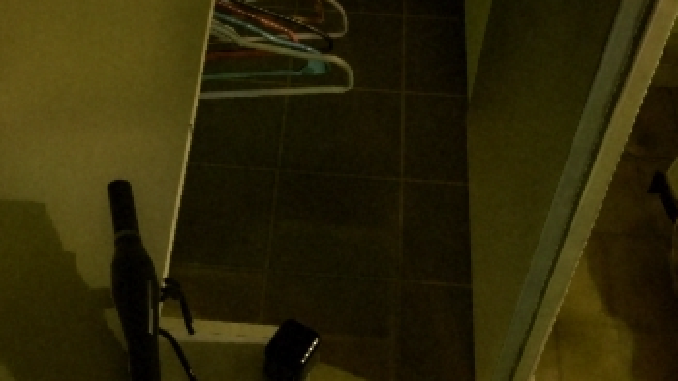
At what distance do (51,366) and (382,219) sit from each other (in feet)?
5.845

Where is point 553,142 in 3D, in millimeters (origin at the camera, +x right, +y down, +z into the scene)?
(339, -77, 1704)

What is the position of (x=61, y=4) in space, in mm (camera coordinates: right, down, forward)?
(-297, -199, 1118)

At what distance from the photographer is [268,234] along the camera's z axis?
253.3 cm

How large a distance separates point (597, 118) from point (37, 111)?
2.761ft

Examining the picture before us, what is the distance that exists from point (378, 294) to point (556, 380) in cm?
63.1

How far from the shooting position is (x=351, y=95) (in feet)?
9.348

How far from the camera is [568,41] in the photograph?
164.9 centimetres

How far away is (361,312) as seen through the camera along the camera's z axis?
2.409 m

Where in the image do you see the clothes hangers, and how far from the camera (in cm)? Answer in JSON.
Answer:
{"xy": [214, 28], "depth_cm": 133.2}

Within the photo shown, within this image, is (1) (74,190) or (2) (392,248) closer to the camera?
(1) (74,190)

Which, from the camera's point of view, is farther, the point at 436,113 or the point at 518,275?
the point at 436,113

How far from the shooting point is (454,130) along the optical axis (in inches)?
109.78

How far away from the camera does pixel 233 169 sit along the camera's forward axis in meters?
2.659

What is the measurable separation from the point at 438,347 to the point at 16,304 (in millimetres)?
1590

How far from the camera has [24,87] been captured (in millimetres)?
1035

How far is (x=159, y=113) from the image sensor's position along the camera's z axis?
1023 mm

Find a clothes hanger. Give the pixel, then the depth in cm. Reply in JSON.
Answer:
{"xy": [310, 66], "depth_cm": 145.7}

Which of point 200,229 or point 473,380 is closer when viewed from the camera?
point 473,380
